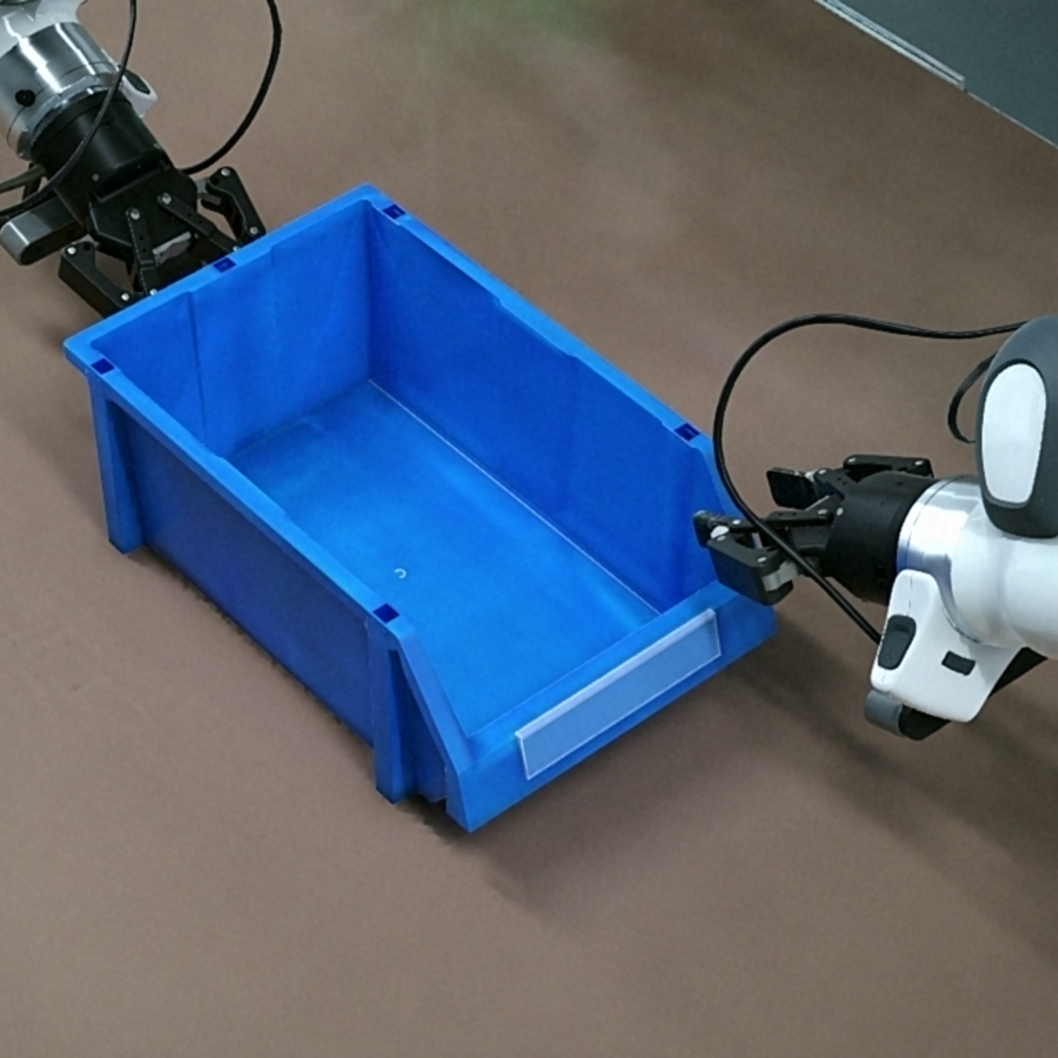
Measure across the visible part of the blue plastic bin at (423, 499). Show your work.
Real size ≈ 41.2 cm
Edge pixels: (182, 279), (651, 714)
Apparent size = √((651 − 182)² + (714 − 279)²) = 640 px
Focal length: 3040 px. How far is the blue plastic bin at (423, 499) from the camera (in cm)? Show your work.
Distance = focal length × real size ÷ apparent size = 3040 × 41.2 ÷ 640 = 195.7 cm
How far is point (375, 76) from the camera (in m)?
2.337
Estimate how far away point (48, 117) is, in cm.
200.8
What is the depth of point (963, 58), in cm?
357.3
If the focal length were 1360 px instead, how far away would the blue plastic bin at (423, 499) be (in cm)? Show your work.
Distance = focal length × real size ÷ apparent size = 1360 × 41.2 ÷ 640 = 87.6 cm
